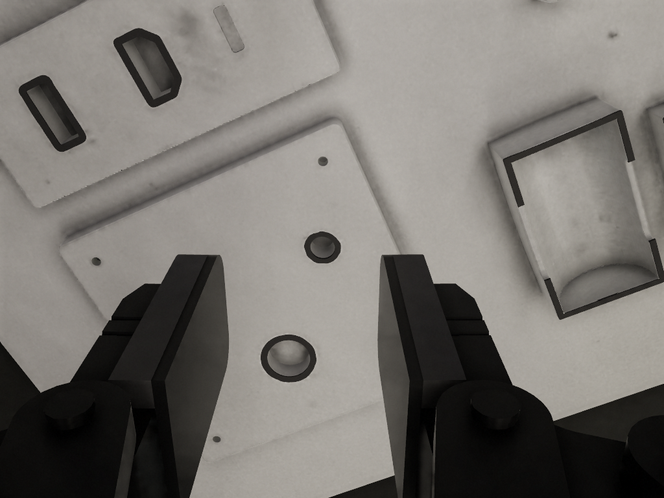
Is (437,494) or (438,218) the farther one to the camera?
(438,218)

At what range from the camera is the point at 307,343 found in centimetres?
25.3

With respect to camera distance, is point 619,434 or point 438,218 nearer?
point 438,218

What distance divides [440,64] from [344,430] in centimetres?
15.7

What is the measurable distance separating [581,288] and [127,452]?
210mm

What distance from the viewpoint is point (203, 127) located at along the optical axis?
0.217 meters

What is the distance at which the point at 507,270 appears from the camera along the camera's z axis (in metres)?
0.251

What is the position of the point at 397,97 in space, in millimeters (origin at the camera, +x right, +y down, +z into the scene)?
(22, -51, 222)

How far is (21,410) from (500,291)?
0.209 metres

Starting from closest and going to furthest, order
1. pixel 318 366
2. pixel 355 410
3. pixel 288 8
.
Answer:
pixel 288 8 < pixel 318 366 < pixel 355 410

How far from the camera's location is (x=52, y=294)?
9.97 inches

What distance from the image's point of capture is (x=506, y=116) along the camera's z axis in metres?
0.225

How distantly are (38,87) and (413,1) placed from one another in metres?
0.127

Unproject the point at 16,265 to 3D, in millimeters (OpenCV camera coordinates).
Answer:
(-119, 6, 248)

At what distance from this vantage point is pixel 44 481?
60 millimetres

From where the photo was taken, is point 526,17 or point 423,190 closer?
point 526,17

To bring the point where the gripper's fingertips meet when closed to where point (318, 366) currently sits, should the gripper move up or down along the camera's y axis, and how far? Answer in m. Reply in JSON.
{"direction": "down", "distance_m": 0.034}

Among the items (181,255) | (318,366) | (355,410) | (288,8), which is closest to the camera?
(181,255)

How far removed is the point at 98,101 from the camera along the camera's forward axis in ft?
0.699

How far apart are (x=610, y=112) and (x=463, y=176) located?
0.052 meters

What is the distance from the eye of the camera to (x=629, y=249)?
0.783ft

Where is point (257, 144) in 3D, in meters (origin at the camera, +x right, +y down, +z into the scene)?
(-0.026, -0.036, 0.229)

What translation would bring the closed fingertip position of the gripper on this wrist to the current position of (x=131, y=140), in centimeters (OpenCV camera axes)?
(-6.2, -4.8, 11.0)

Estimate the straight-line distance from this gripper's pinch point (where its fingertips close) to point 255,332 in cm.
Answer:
14.6

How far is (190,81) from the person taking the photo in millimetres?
211

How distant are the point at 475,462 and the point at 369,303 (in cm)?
18.3

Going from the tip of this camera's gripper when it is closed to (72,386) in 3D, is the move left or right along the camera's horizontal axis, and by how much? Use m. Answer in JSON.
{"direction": "left", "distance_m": 0.024}
